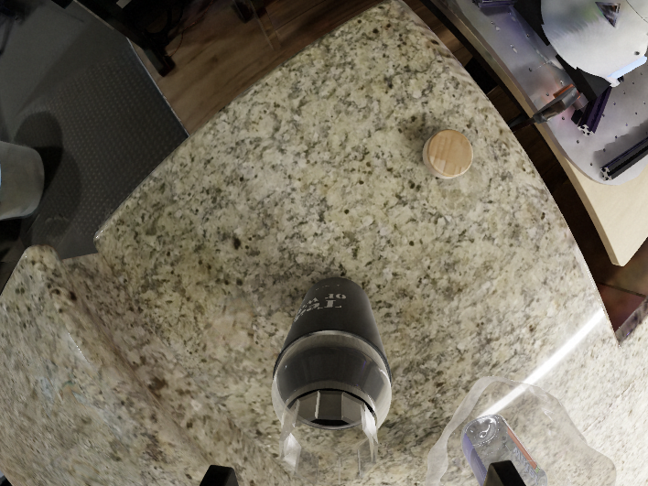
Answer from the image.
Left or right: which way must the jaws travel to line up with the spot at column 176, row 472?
left
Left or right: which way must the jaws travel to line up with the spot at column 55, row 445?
left
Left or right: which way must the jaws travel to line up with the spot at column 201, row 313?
left
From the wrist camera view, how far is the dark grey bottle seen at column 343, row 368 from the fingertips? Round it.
approximately 7 centimeters
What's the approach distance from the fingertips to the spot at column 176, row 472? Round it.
approximately 14 centimeters
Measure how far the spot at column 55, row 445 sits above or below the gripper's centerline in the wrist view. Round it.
19 centimeters down
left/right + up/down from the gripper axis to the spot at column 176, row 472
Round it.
17 centimeters left; 16 centimeters down
